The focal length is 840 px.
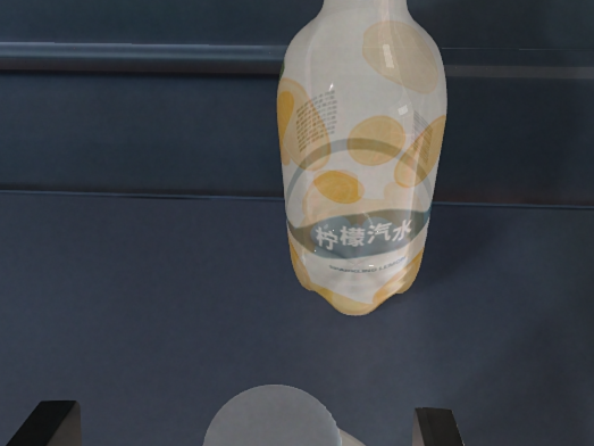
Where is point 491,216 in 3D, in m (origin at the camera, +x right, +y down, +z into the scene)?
(0.106, -0.003, 0.455)

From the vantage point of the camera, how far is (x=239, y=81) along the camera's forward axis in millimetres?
406

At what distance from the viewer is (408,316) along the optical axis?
16.62 inches

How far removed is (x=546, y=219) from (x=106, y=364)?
9.58 inches

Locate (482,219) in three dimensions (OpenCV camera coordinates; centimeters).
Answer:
(10.1, -0.2, 45.4)

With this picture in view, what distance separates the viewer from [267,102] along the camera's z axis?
41.8 cm

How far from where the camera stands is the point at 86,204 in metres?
0.471

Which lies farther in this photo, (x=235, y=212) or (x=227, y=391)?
(x=235, y=212)

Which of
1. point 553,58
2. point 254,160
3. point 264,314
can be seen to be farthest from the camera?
point 254,160

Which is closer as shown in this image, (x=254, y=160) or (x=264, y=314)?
(x=264, y=314)

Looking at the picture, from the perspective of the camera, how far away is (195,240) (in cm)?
45.4

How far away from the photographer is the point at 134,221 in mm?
463

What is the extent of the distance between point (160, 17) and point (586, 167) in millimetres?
236

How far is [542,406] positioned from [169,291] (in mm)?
193

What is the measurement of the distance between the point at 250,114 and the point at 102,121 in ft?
0.258

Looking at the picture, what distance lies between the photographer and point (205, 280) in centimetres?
43.9

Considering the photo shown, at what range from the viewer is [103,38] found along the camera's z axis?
388mm

